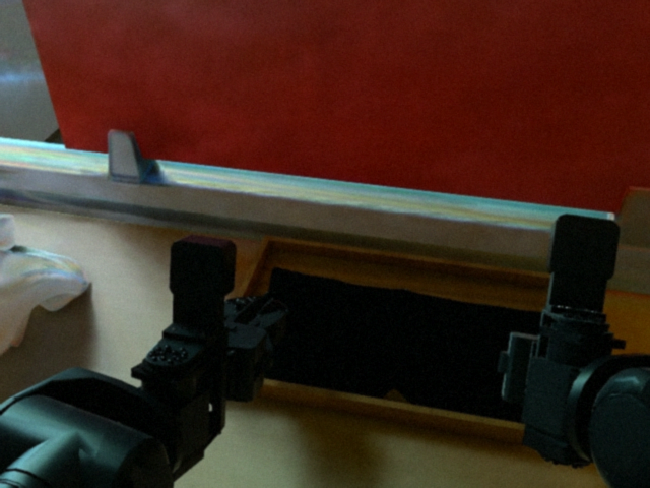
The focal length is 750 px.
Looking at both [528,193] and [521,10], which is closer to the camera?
[521,10]

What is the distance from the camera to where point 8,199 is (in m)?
1.121

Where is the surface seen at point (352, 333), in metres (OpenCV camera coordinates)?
(0.030, 0.097, 0.809)

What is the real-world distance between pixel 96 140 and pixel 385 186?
1.336 feet

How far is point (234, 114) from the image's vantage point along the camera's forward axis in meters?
0.966

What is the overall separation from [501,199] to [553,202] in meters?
0.063

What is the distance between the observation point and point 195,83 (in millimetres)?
950

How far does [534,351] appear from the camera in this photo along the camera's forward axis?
23.29 inches

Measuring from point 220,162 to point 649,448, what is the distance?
73.2 cm

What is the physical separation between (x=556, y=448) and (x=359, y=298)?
1.193 feet

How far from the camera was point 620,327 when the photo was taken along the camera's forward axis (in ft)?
2.898

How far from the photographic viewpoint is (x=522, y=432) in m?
0.752

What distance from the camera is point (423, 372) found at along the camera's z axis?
0.824m

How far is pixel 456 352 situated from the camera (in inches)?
31.16

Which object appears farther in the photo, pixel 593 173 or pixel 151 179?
pixel 151 179

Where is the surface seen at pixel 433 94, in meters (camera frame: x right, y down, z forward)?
(0.127, -0.175, 0.880)

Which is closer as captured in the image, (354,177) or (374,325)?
(374,325)

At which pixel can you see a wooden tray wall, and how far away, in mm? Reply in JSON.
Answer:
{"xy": [387, 257], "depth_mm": 958}
